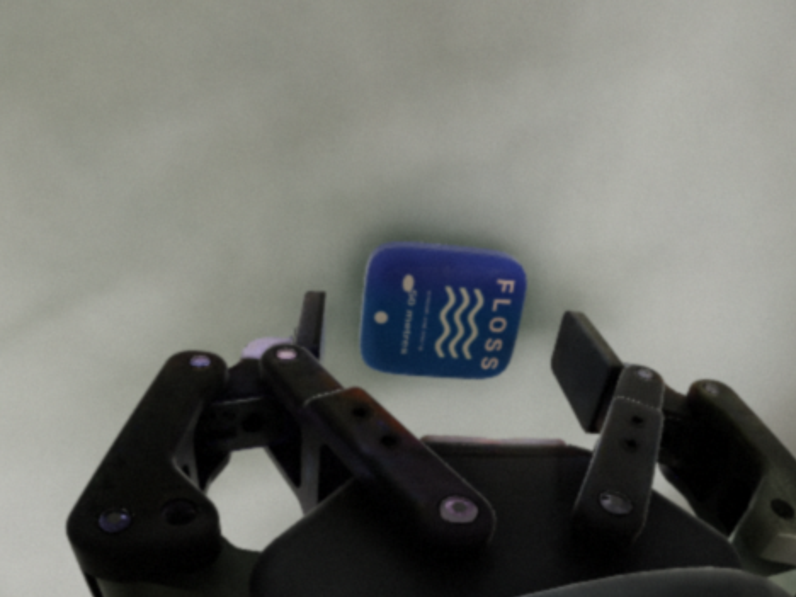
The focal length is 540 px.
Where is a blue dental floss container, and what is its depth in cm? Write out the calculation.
Position in the image: (444, 312)
Edges: (362, 303), (520, 319)
Apparent span = sqrt((520 - 362)**2 + (319 - 303)**2) = 159 px
True span ~ 5.1 cm
Distance = focal length * true span / apparent span = 540 * 5.1 / 159 = 17.3 cm
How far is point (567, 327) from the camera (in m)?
0.158
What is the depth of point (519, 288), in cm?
16.5
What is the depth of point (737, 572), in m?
0.039
